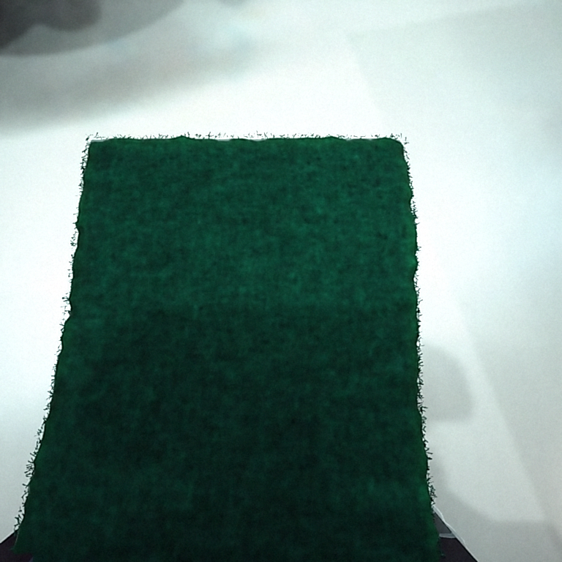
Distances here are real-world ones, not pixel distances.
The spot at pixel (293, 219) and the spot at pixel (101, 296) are 4 cm apart.
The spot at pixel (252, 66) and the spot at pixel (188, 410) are 19 cm apart.
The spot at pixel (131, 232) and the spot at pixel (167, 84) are 15 cm apart.
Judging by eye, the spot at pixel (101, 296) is 10 cm from the camera.
